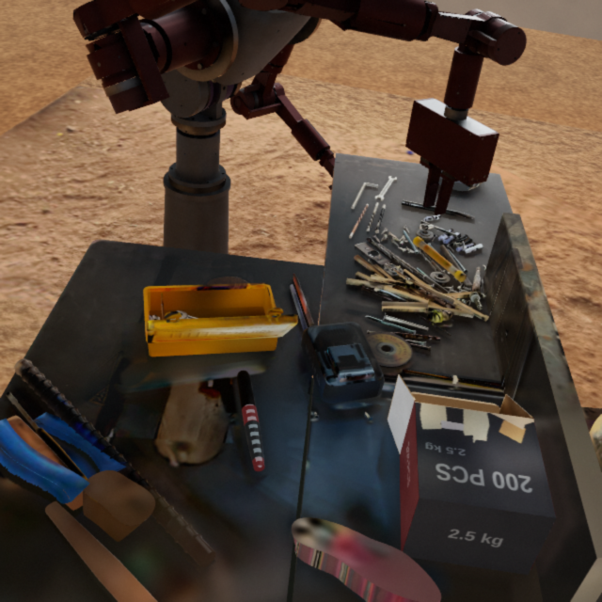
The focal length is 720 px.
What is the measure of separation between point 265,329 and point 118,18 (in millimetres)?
565

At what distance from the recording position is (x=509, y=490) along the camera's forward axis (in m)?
0.702

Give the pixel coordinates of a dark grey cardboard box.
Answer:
(483, 455)

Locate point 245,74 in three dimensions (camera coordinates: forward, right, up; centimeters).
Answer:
(148.1, -11.5, 46.4)

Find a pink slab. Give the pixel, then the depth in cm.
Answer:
[402, 577], 69.6 cm

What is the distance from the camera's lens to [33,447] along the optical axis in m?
0.779

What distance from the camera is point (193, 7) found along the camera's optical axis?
129.2 centimetres

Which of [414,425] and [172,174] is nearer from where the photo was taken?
[414,425]

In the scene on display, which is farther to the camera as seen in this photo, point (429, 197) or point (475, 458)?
point (429, 197)

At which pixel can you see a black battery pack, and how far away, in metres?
(336, 349), 0.925 metres

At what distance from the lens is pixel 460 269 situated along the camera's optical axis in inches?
46.17

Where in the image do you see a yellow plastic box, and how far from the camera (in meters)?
(239, 331), 0.879 meters

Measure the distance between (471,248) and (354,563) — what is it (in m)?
0.670

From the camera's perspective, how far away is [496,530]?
2.296 ft

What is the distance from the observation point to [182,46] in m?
1.240

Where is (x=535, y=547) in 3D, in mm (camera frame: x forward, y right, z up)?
(709, 230, -242)

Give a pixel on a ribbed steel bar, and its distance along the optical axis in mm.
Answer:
(206, 553), 691 mm

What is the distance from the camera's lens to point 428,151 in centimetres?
120.9

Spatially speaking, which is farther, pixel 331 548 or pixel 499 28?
pixel 499 28

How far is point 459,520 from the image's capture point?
27.42 inches

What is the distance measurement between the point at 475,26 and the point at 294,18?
470mm

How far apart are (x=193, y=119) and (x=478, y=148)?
2.349 feet
